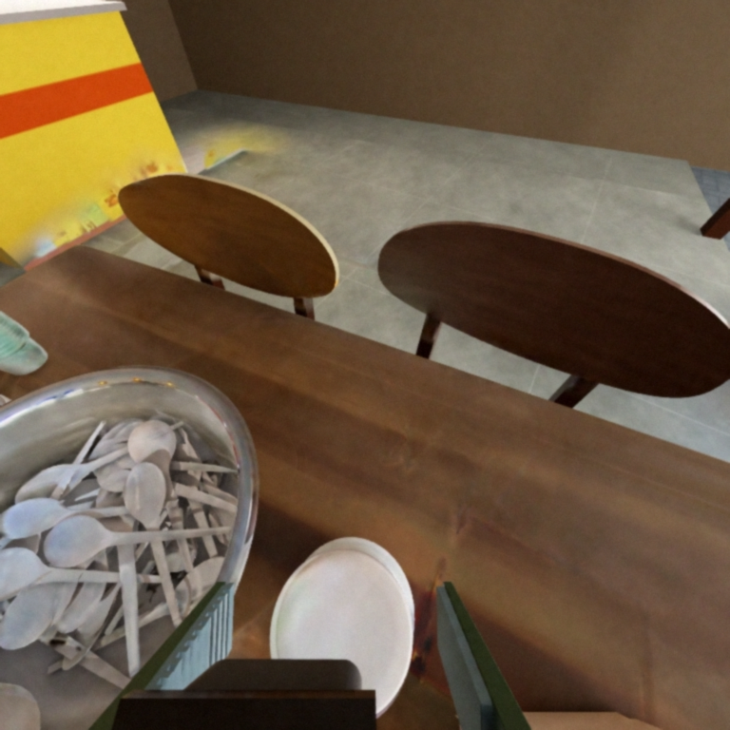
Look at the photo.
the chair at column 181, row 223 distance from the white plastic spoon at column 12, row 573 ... 54.0 cm
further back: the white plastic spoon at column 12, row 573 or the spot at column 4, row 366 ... the spot at column 4, row 366
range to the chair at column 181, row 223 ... 55.9 cm
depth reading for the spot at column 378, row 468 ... 36.7 cm
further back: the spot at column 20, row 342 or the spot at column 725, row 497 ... the spot at column 20, row 342
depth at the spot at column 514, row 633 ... 27.8 cm
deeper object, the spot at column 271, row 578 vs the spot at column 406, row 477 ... the spot at column 406, row 477
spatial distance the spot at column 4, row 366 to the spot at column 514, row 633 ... 70.8 cm
